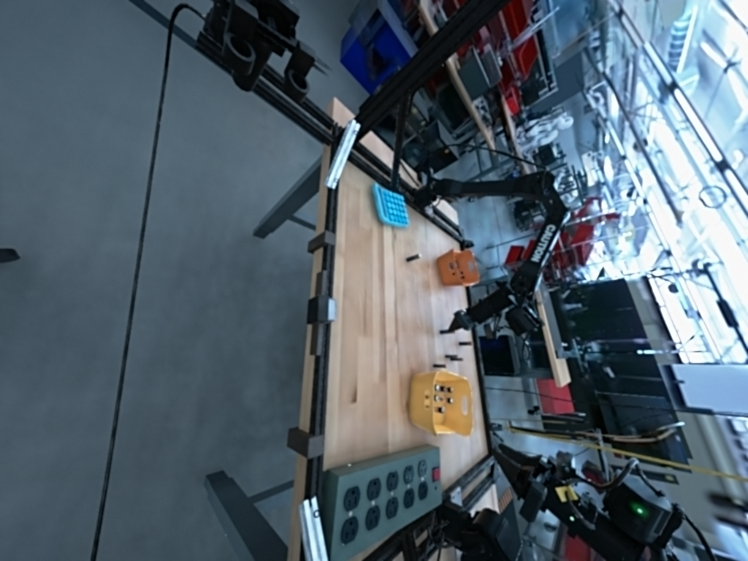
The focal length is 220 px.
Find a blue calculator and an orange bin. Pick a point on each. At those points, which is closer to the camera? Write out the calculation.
Blue calculator: pixel (388, 207), depth ≈ 66.8 cm
Orange bin: pixel (465, 256), depth ≈ 94.8 cm
Compare the depths: 66.8 < 94.8
Answer: blue calculator
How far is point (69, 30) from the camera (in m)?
0.887
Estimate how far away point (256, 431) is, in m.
1.019
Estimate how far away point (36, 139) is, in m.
0.766
